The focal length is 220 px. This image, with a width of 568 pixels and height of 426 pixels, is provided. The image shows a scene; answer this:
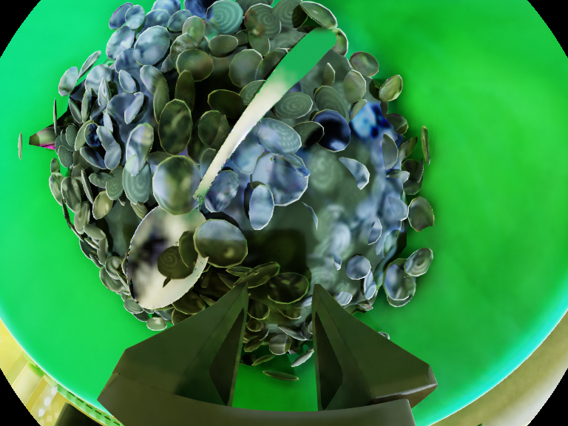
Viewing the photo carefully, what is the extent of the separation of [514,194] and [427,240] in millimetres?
64

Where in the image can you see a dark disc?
(277, 286)

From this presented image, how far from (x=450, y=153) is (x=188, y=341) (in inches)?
5.69

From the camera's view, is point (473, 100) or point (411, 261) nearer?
point (473, 100)

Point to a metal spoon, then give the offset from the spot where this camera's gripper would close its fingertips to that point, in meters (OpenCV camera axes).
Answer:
[166,225], offset (-0.056, -0.035, -0.014)

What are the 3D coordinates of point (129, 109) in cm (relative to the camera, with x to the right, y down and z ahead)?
(-8.1, -5.4, 8.8)

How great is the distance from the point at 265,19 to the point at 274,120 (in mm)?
63

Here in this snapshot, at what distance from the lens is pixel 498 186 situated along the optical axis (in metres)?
0.071

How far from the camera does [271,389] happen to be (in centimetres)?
12.9

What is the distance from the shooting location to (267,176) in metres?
0.098

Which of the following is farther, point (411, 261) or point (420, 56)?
point (411, 261)

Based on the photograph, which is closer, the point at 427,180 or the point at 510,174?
the point at 510,174

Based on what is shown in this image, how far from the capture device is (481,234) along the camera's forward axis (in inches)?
3.26

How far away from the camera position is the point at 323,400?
0.069 meters

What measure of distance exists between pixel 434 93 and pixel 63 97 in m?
0.256

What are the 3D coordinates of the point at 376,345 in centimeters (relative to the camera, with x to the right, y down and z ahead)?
(2.6, 3.7, 5.2)

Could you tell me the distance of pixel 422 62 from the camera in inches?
3.31

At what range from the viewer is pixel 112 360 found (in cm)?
10.7

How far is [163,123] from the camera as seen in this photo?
0.082m
